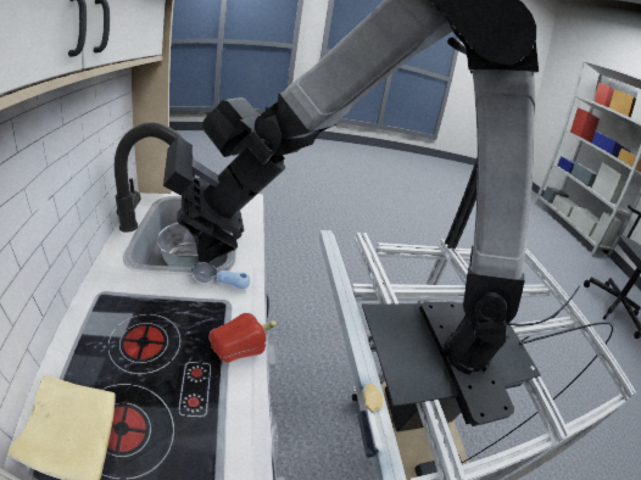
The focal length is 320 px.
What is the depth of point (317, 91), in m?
0.30
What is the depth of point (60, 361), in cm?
30.1
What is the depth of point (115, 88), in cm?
44.7
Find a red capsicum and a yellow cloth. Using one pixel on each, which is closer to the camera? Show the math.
Red capsicum: pixel (235, 338), depth ≈ 32.8 cm
Yellow cloth: pixel (70, 446), depth ≈ 21.6 cm
Depths: 21.6 < 32.8
Closer: yellow cloth
